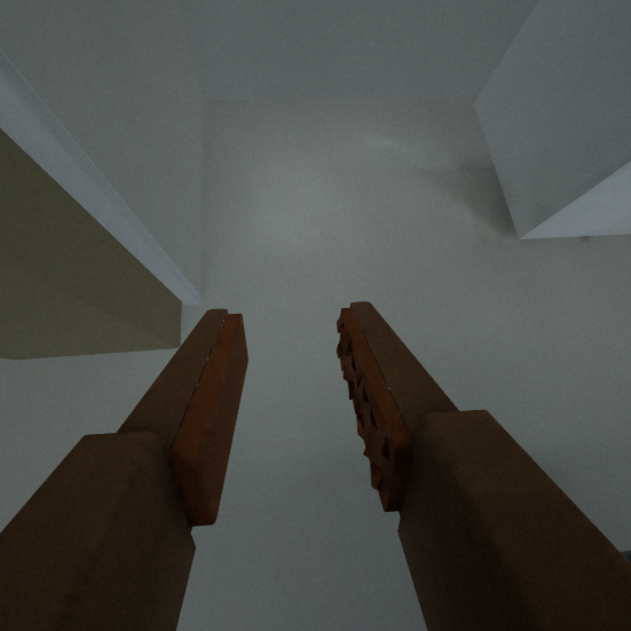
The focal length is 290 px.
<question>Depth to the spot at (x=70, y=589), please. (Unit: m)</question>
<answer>0.017 meters.</answer>
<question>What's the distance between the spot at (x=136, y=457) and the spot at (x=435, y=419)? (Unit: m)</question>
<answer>0.027 meters.</answer>
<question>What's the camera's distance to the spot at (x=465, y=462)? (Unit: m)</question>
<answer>0.025 meters.</answer>
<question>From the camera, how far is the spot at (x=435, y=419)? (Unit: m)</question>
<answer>0.029 meters.</answer>
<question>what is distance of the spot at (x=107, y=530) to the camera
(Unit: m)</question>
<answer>0.020 meters.</answer>
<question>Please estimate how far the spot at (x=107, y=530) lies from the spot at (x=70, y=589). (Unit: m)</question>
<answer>0.003 meters.</answer>
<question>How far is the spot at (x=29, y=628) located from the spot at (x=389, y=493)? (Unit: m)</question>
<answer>0.031 meters.</answer>
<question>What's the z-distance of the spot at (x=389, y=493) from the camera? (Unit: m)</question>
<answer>0.034 meters.</answer>
